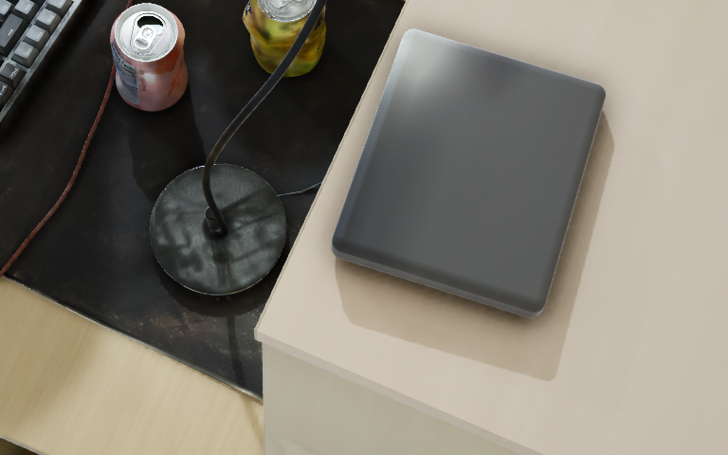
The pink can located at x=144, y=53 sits 1.4 m from the camera.
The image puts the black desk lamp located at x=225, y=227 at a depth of 1.4 m.
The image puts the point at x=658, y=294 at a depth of 0.6 m.
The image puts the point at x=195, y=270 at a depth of 1.4 m.
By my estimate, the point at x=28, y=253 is 1.4 m from the camera.
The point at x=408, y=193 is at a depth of 0.6 m.
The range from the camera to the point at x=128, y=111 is 1.5 m.
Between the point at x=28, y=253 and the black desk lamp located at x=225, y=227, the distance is 0.2 m.
